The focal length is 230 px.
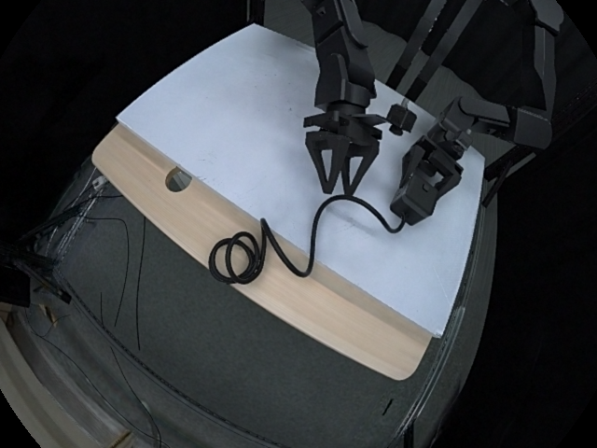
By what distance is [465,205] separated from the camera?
42.8cm

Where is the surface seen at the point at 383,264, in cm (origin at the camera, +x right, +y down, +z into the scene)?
(13.9, 6.6, 36.1)

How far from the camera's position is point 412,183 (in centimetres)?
35.1

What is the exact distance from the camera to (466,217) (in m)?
0.42

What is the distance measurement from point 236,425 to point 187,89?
121.8 centimetres

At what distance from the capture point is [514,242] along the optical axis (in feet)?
3.33

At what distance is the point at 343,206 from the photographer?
1.255ft

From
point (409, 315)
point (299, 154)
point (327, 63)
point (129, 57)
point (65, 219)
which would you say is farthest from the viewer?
point (129, 57)

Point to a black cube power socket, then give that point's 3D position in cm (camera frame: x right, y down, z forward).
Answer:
[421,191], at (20.2, -5.3, 34.8)

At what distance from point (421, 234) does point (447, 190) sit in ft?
0.31

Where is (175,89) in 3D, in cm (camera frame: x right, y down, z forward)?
(-27.6, -30.4, 41.9)

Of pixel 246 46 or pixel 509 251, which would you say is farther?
pixel 509 251

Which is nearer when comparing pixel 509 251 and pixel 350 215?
pixel 350 215

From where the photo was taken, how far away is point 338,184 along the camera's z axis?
39.5 centimetres

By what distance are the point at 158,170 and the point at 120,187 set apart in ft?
0.28

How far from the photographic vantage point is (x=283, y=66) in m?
0.48

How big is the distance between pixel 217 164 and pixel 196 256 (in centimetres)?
15.6

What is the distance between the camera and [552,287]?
0.62 metres
